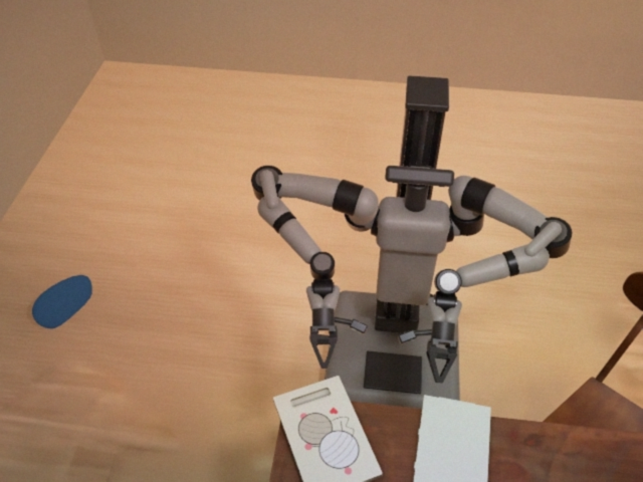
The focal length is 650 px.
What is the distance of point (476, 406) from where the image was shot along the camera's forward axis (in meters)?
1.610

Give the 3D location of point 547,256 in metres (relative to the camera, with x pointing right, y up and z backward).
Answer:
(0.550, -0.038, -1.595)

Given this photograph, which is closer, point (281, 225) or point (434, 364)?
point (434, 364)

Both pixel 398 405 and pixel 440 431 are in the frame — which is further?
pixel 398 405

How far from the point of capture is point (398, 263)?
194.5cm

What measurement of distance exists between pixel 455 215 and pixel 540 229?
0.840ft

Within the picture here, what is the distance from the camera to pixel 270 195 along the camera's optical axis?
5.627ft

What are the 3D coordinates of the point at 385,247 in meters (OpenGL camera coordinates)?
(0.181, -0.019, -1.855)

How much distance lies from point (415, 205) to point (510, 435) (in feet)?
2.080

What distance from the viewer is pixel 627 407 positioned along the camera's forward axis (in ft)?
6.358

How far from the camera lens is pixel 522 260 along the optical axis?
159.2 centimetres

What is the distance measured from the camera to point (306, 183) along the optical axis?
1746mm

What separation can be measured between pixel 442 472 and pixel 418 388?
0.757 m

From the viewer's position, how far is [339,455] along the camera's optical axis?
1.521 m

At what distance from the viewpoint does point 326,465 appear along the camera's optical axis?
1.505 metres

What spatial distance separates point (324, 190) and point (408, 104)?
0.310 metres

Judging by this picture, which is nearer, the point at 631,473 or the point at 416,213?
the point at 631,473
